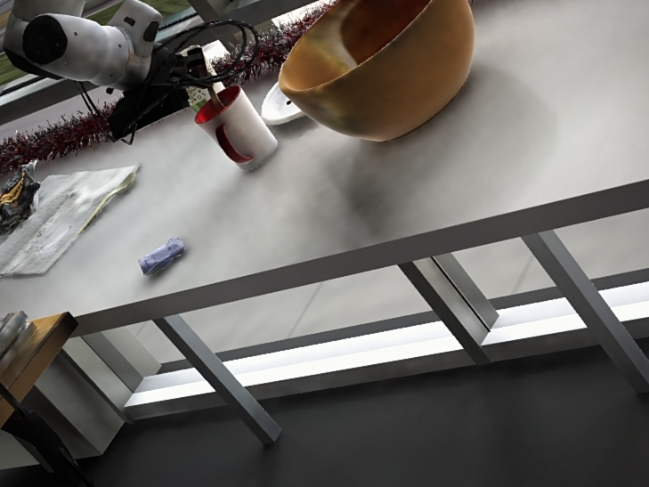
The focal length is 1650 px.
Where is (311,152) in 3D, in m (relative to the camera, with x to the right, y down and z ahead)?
(-0.020, -0.136, 2.470)

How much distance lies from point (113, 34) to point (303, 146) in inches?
13.68

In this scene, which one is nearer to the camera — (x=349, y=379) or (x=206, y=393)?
(x=349, y=379)

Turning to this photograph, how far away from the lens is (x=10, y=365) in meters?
2.458

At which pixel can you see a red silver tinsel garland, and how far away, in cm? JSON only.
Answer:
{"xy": [84, 128], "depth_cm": 312.6}

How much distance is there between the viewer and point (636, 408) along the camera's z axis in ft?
10.045

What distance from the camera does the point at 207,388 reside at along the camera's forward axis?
13.448 ft

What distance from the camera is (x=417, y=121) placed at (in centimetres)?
227.1

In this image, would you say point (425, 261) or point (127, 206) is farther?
point (425, 261)

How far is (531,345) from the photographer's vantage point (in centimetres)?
338.8

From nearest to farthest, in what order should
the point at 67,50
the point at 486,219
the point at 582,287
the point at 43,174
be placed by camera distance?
the point at 486,219
the point at 67,50
the point at 582,287
the point at 43,174

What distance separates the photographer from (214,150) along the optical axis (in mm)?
2736

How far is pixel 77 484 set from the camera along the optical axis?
96.54 inches

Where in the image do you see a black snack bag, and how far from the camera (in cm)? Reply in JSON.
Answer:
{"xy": [25, 187], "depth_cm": 304.7}

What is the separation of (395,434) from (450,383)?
162 millimetres

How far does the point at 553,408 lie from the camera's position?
322.5cm

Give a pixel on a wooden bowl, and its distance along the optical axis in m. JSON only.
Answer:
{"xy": [421, 48], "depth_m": 2.194}

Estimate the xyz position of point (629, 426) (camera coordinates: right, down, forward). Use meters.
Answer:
(0.564, 0.337, 3.033)

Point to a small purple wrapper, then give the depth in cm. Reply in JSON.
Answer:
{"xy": [154, 261], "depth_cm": 247.5}

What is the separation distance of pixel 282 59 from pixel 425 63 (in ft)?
2.205

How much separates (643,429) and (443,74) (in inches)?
41.25
